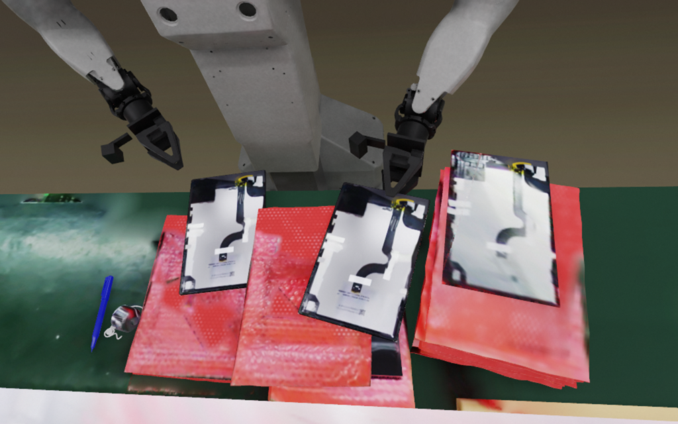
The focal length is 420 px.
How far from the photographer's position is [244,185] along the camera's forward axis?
828mm

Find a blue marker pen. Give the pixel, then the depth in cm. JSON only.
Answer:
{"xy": [108, 279], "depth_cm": 79.0}

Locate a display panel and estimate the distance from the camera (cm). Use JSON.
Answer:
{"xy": [358, 256], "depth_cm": 66.8}

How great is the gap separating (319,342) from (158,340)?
288 millimetres

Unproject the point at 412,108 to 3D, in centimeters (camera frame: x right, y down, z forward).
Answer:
(13.4, -18.9, 76.9)

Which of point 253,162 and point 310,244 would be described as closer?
point 310,244

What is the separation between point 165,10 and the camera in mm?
656

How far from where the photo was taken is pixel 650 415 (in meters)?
0.59

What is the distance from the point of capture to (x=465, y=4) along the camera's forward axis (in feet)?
2.32

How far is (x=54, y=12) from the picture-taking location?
79.8cm

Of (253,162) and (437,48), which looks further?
(253,162)

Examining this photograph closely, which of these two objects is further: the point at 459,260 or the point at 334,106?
the point at 334,106

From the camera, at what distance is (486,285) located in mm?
596

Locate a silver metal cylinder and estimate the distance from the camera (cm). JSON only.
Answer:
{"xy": [127, 322], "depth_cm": 72.2}

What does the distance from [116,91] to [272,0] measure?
42.9 centimetres

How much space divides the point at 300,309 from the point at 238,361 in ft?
0.38

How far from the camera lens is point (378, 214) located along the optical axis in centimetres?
70.1

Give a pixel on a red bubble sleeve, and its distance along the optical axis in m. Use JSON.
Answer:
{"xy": [289, 347], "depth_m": 0.617}

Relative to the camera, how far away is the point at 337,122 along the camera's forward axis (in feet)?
4.36

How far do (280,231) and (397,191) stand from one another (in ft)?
0.68

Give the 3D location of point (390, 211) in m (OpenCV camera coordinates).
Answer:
(0.087, -0.002, 0.702)
